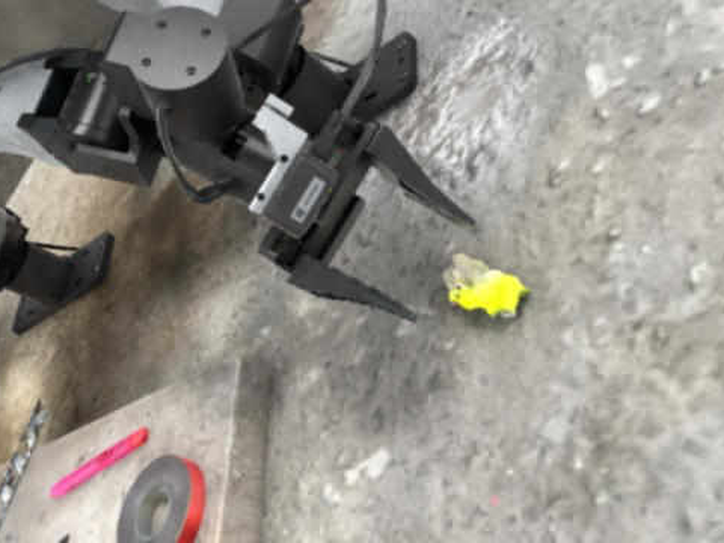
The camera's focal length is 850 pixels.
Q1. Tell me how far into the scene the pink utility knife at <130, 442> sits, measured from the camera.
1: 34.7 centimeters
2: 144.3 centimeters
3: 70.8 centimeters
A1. 3

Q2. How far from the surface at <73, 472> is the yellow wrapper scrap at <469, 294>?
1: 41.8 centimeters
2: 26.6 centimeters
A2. 1

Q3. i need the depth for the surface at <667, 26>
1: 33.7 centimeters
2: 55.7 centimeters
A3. 2

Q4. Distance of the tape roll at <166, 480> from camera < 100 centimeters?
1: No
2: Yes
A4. 2

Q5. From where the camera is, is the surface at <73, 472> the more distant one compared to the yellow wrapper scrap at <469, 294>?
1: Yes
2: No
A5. 1

